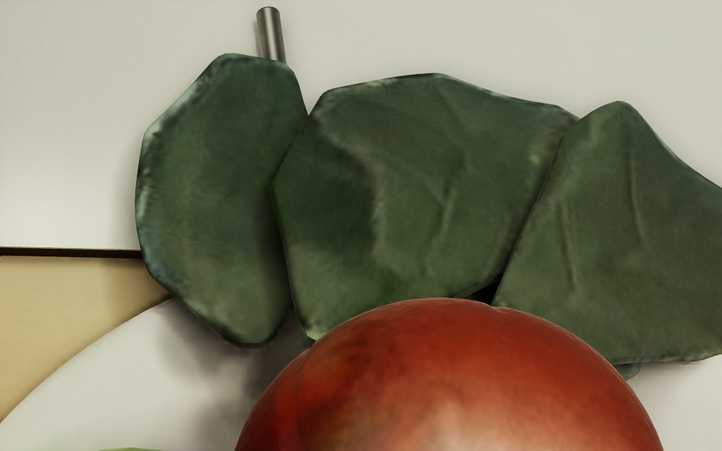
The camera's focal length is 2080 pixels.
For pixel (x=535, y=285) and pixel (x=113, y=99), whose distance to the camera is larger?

Pixel (x=113, y=99).

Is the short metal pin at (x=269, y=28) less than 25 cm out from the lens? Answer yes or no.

No.

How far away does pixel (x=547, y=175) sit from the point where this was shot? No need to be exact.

About 46 cm.

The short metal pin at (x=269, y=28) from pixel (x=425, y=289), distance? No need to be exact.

About 10 cm.

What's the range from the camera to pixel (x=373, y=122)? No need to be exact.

About 47 cm.

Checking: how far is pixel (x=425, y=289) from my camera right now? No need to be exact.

About 44 cm.

